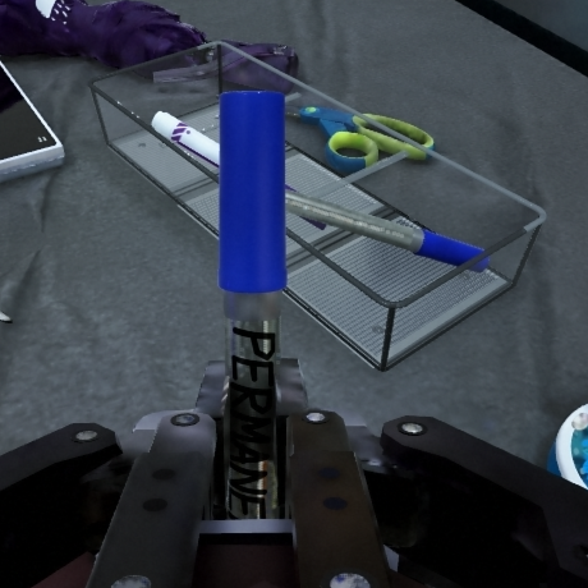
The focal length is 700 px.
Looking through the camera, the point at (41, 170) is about 53.6 centimetres away.
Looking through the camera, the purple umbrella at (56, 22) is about 67.5 centimetres away.
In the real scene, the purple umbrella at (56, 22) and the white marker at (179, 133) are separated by 30.4 centimetres, point to point.
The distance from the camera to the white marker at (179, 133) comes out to 47.0 centimetres.
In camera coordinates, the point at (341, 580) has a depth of 8.4 centimetres.
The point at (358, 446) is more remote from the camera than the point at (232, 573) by 4.1 centimetres.
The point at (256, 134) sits 15.5 centimetres from the camera.
